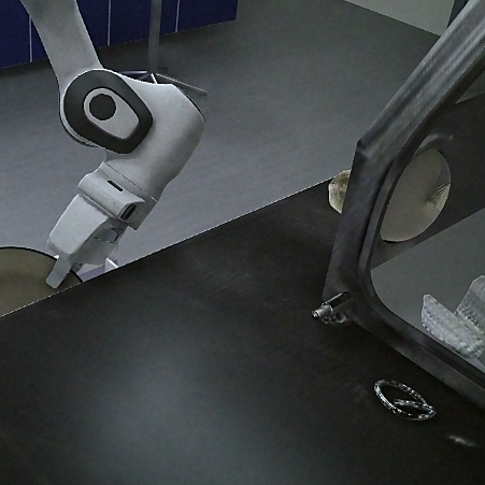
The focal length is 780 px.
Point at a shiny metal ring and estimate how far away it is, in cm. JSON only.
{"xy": [431, 410], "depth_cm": 79.9}
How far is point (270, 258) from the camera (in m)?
1.028
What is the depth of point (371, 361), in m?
0.876
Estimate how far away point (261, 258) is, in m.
1.027
